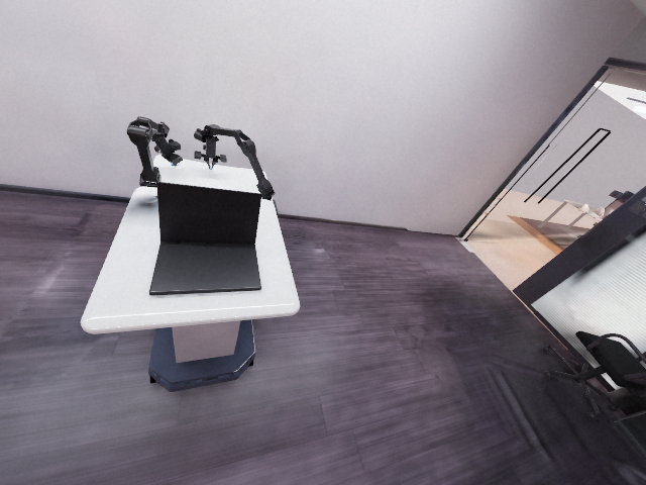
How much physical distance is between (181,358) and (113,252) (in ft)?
2.059

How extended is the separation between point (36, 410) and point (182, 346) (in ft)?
2.081

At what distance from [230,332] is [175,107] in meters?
1.637

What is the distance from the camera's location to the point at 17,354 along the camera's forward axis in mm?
1183

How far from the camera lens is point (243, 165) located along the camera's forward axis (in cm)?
217.7

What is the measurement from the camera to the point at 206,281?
93.5 cm

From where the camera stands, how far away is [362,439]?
137.1cm

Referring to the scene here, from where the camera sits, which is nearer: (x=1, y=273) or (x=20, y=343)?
(x=20, y=343)

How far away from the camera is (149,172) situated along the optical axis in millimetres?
1254

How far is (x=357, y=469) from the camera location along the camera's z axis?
4.145ft

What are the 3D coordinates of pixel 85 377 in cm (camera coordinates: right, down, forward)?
(-115.9, 65.7, 119.7)

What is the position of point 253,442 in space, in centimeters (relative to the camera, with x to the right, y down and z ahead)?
(-34.2, 98.6, 121.5)

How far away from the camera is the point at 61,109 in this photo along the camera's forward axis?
63.58 inches

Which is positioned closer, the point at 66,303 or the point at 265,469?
the point at 265,469

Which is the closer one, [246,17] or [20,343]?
[20,343]

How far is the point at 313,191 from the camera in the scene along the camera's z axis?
2.552 m

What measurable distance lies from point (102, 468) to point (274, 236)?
1.183m
